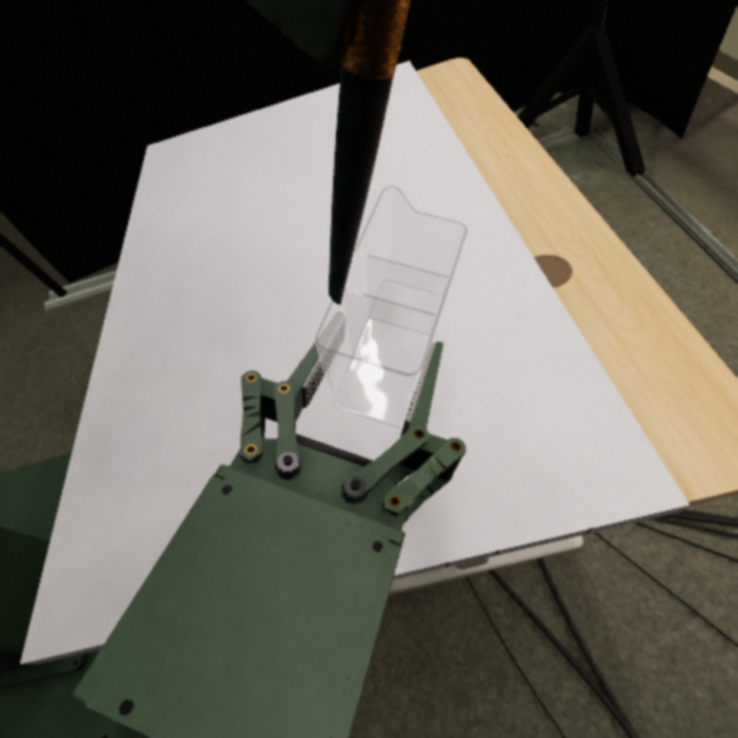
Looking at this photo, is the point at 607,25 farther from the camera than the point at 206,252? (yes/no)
yes

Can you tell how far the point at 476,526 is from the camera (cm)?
Close to 30.8 centimeters.

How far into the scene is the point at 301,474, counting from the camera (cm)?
21.0 centimeters from the camera.

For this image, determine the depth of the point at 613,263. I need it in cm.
Depth: 43.4 centimeters.

